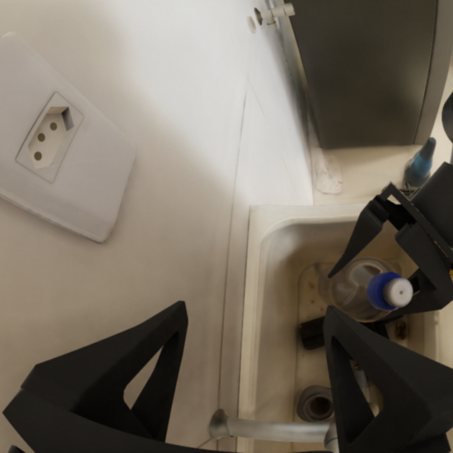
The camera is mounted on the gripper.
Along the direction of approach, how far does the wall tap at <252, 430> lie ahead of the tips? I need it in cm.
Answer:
1.4
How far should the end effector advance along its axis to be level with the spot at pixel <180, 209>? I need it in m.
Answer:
0.104
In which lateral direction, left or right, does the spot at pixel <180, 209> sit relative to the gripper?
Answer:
left
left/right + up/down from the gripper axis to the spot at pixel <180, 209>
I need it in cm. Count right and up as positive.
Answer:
(-6.5, 1.8)
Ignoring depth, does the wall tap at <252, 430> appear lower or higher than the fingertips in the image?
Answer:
lower
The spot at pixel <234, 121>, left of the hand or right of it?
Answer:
left
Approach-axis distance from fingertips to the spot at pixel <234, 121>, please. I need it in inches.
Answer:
10.6
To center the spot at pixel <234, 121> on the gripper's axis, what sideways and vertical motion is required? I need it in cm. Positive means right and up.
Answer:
(-3.5, 9.3)
